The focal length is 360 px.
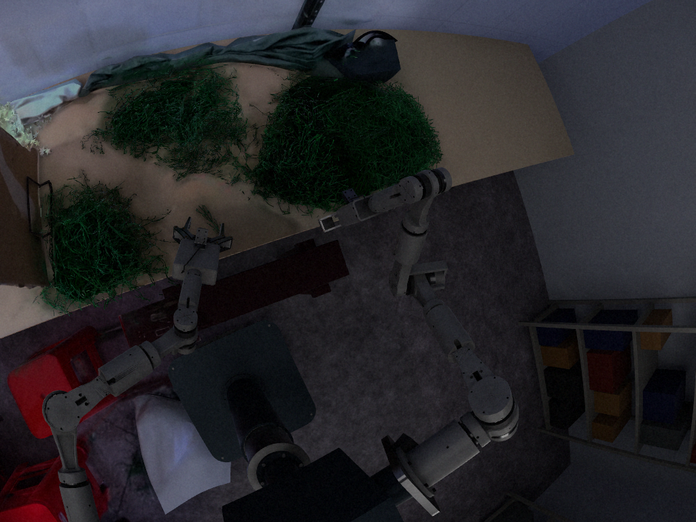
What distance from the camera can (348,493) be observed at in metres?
0.51

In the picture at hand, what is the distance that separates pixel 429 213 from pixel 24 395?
2.31m

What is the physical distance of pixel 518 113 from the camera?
149.5 centimetres

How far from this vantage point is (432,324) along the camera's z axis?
701 millimetres

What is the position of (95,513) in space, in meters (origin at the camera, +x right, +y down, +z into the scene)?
(-0.426, 0.426, 0.390)

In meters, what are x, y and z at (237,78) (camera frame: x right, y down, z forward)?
(-0.348, -0.575, 0.992)

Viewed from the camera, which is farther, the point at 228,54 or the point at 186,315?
the point at 228,54

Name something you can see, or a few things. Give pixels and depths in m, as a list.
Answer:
- dark maroon bench (255, 287): 1.226 m
- dark bag (376, 63): 1.073 m
- grey-green cloth (281, 54): 0.991 m

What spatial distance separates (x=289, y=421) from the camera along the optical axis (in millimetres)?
1486

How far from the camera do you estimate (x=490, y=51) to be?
1.48 m

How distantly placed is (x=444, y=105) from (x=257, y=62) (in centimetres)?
73.8

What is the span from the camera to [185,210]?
2.991 ft

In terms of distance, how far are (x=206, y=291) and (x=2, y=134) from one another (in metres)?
0.82

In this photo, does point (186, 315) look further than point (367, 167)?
No

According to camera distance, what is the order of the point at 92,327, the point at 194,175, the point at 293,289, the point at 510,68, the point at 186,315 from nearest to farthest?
the point at 186,315
the point at 194,175
the point at 293,289
the point at 92,327
the point at 510,68

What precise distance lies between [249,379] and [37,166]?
113.5 cm

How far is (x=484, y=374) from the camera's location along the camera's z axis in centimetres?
57.2

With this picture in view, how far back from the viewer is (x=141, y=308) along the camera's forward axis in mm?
1063
